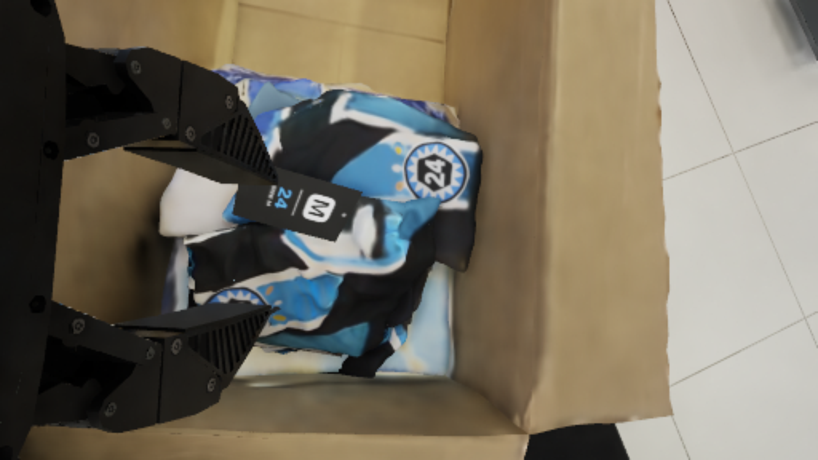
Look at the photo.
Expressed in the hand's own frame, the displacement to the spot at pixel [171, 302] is 178 mm to the left, 52 mm down and 222 mm forward.
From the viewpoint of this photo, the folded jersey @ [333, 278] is 401 mm away.
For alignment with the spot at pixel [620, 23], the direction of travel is right.
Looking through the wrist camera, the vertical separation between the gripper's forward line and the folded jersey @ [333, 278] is 26 mm down.
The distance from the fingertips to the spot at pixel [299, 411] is 152 mm.
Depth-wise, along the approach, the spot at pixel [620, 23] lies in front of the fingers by 209 mm.
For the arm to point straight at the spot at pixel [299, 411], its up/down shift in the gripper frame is 112 mm down.
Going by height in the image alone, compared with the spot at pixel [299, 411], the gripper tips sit higher.
